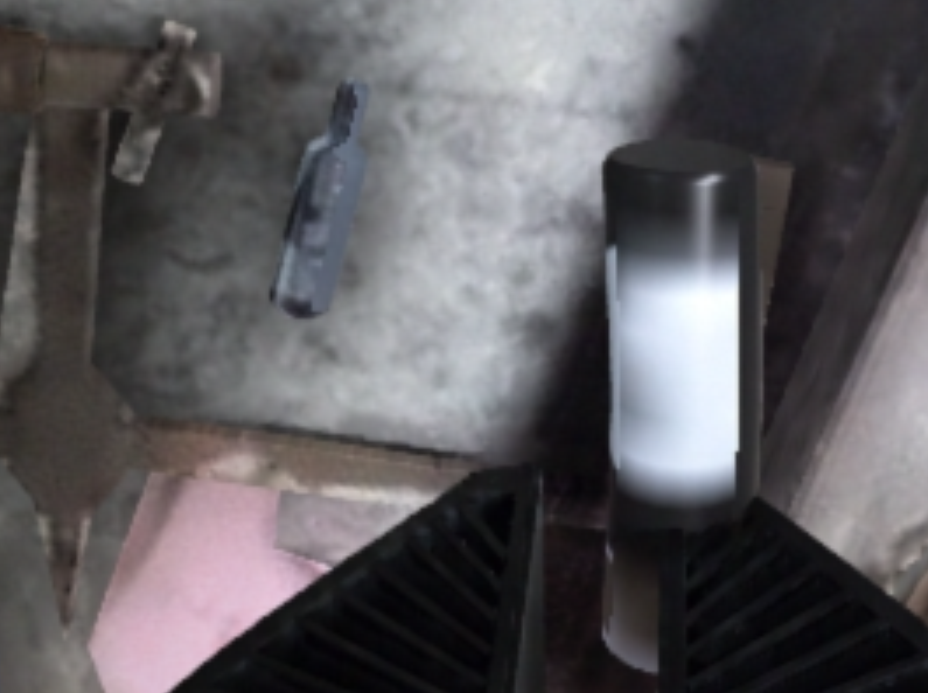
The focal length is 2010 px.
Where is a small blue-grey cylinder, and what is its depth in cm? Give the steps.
Location: (327, 190)
Opposite edges: (295, 318), (356, 81)
Apparent span = sqrt((356 - 295)^2 + (318 - 81)^2) = 245 px
Actual span ≈ 3.9 cm
Distance = focal length * actual span / apparent span = 2010 * 3.9 / 245 = 32.0 cm
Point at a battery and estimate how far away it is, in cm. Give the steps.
Location: (702, 285)
Opposite edges: (613, 406), (762, 406)
Apparent span = 762 - 613 = 149 px
Actual span ≈ 1.1 cm
Distance = focal length * actual span / apparent span = 2010 * 1.1 / 149 = 14.8 cm
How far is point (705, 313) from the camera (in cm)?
14.1
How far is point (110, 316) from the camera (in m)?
0.32
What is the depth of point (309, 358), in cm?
32.5
